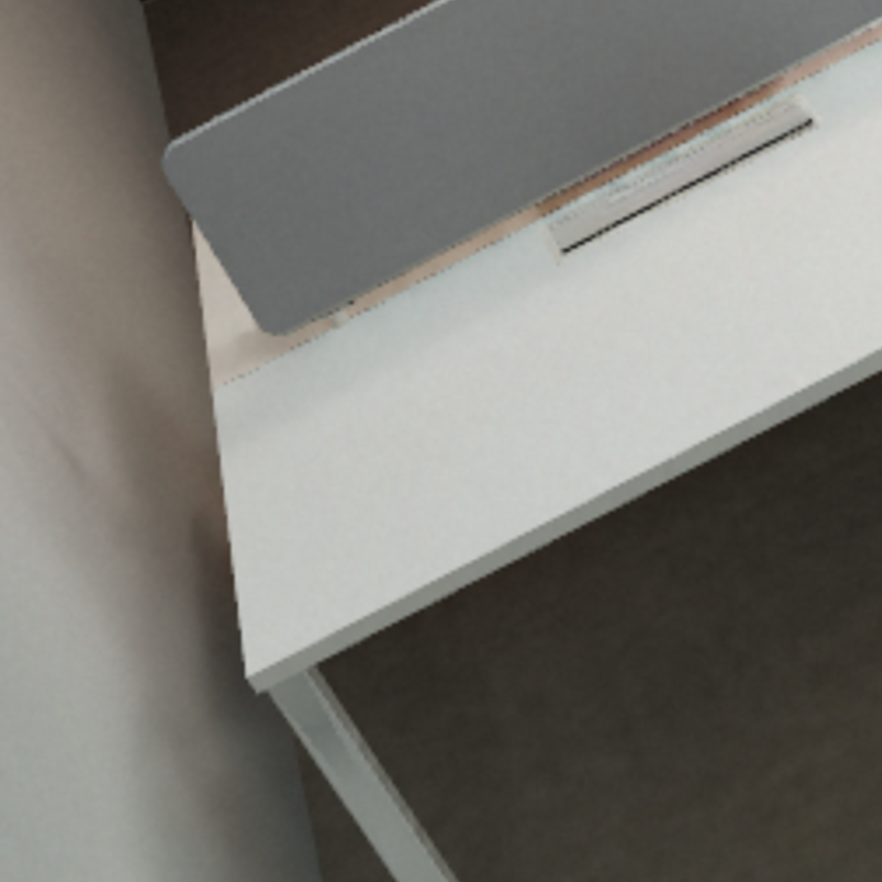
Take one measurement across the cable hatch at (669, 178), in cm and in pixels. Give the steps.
Physical size ≈ 36.7 cm
Opposite edges: (556, 238), (801, 109)
Size in the image = √((801 − 556)² + (238 − 109)²) = 277 px
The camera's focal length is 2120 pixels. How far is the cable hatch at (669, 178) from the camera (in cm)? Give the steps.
Depth = focal length × physical size / size in the image = 2120 × 36.7 / 277 = 280.9 cm
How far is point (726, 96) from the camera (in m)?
2.867
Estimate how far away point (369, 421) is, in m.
2.647
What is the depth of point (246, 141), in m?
2.781
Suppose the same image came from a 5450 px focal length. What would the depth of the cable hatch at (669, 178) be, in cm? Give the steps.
Depth = focal length × physical size / size in the image = 5450 × 36.7 / 277 = 722.1 cm
